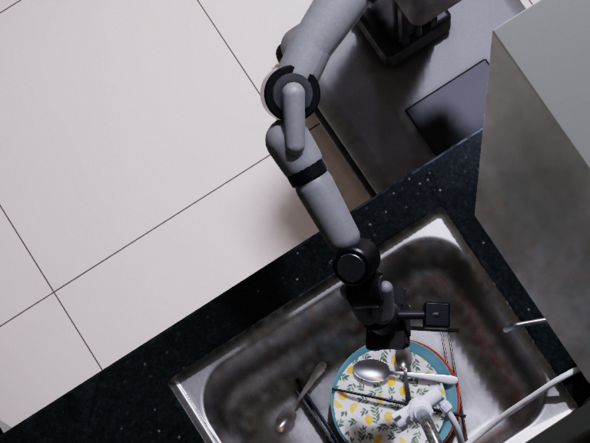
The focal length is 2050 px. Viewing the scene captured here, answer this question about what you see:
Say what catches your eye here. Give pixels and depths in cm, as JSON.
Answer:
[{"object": "spoon", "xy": [402, 355], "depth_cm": 362.9}, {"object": "hose", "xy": [558, 381], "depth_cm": 339.4}, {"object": "teaspoon", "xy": [287, 415], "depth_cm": 366.1}, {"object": "large metal utensil", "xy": [364, 370], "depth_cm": 363.9}]

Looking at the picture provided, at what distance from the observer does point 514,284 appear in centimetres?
344.7

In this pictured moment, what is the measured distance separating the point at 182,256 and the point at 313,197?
122.3cm

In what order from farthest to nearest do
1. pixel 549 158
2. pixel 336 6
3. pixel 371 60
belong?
pixel 371 60
pixel 336 6
pixel 549 158

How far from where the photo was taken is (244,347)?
3485mm

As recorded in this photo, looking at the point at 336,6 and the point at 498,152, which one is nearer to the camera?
the point at 498,152

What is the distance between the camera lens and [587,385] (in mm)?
3402

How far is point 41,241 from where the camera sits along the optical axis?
14.465 feet

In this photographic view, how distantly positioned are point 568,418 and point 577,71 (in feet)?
1.094

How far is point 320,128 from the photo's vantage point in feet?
14.517

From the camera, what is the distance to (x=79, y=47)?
4500mm

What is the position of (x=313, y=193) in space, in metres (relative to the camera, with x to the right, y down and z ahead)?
(0.028, -0.044, 3.192)

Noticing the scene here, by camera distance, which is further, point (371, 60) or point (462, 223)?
point (371, 60)

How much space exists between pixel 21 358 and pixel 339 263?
133.5cm

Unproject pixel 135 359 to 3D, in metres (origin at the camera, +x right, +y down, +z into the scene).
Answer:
(-0.268, 0.232, 3.460)

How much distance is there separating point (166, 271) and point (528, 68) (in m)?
2.469

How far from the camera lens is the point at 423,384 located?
3.631m

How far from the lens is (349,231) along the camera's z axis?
3207 mm
